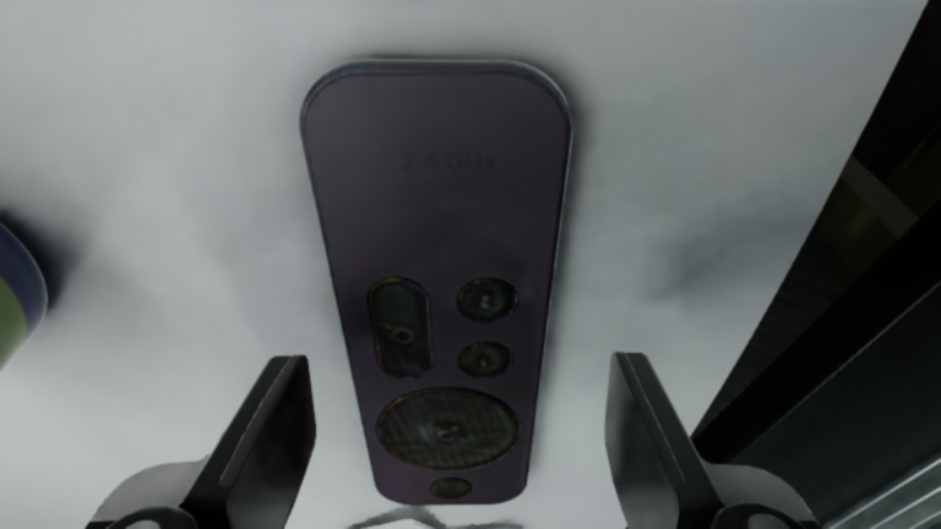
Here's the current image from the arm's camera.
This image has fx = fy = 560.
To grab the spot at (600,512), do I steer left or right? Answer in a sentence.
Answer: Relative to my fingers, the spot at (600,512) is on my right.
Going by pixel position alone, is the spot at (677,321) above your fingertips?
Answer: Yes.
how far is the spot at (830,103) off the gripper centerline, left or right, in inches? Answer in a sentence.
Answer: The side-to-side move that centers the gripper on the spot at (830,103) is 2.6in right.
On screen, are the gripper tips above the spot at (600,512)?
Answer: Yes.
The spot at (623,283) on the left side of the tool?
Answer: no
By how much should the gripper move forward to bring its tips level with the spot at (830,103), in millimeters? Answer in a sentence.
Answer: Ignoring sideways offset, the spot at (830,103) is ahead of the fingertips along the approach axis by 7mm.
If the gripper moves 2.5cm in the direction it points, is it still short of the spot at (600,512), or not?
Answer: yes
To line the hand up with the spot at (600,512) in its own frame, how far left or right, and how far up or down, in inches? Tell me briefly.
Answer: Move 1.9in right and 3.7in down.
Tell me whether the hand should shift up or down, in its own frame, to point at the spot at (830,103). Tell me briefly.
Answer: Move the gripper up.
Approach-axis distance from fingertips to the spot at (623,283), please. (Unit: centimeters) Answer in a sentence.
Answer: Projected onto the approach axis, the distance from the fingertips to the spot at (623,283) comes to 1.9cm.
